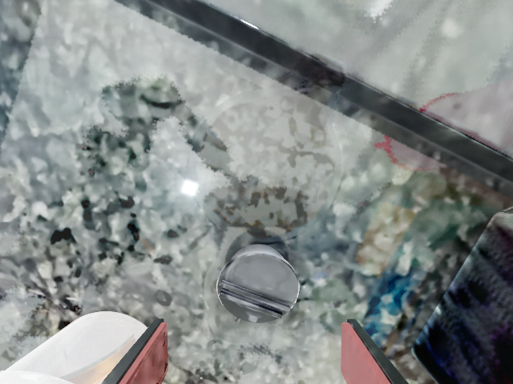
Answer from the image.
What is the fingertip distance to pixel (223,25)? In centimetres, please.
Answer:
About 16.1 cm
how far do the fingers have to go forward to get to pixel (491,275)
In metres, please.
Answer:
About 0.040 m
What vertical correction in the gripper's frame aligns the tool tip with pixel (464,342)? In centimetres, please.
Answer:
Down: 3.0 cm
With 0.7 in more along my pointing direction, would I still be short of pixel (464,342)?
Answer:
Yes
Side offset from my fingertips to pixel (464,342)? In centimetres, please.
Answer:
Right: 13.0 cm
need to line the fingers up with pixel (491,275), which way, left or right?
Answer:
Right
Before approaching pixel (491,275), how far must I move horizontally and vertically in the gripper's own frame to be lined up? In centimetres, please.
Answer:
Right: 14.8 cm, up: 1.1 cm
